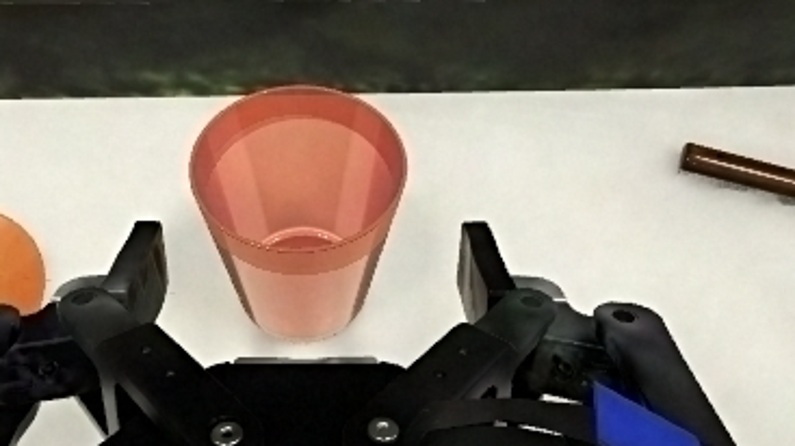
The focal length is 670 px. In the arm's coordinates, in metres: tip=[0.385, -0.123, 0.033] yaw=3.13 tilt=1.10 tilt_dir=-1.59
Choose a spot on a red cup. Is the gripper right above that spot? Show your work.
Red cup: pixel (300, 219)
Where the gripper would land: (314, 299)
Gap right in the picture ~ -0.008 m
Gap up in the picture ~ 0.059 m
Picture right, in the arm's axes = (cos(yaw), sin(yaw)) = (cos(3.13), sin(3.13)) = (-1.000, 0.012)
Picture up, in the arm's axes = (-sin(yaw), cos(yaw)) = (-0.012, -1.000)
Move = gap right * picture right + gap up * picture up = -0.008 * (-1.000, 0.012) + 0.059 * (-0.012, -1.000) = (0.007, -0.059) m
Goal = tip + move = (0.385, -0.123) + (0.007, -0.059) = (0.392, -0.182) m
Distance to move = sqrt(0.007**2 + (-0.059)**2) = 0.059 m
Lined up (within 0.02 m)? 0.059 >= 0.02, so no
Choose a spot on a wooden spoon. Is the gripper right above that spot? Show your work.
Wooden spoon: pixel (746, 169)
Where the gripper would land: (314, 299)
Gap right in the picture ~ 0.209 m
Gap up in the picture ~ 0.088 m
Picture right, in the arm's axes = (cos(yaw), sin(yaw)) = (cos(3.13), sin(3.13)) = (-1.000, 0.012)
Picture up, in the arm's axes = (-sin(yaw), cos(yaw)) = (-0.012, -1.000)
Move = gap right * picture right + gap up * picture up = 0.209 * (-1.000, 0.012) + 0.088 * (-0.012, -1.000) = (-0.210, -0.085) m
Goal = tip + move = (0.385, -0.123) + (-0.210, -0.085) = (0.175, -0.208) m
Distance to move = sqrt((-0.210)**2 + (-0.085)**2) = 0.227 m
Lined up (within 0.02 m)? 0.227 >= 0.02, so no
